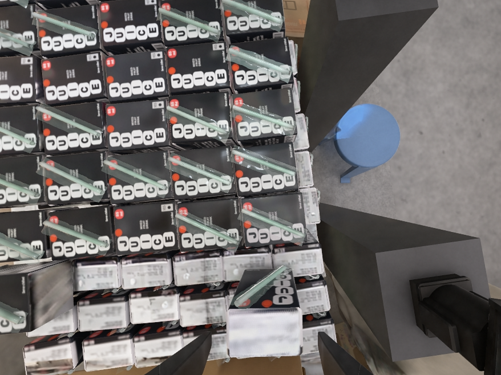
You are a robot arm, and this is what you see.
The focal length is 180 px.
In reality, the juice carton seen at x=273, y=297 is 4.9 cm wide.
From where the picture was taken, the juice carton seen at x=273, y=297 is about 12.6 cm away.
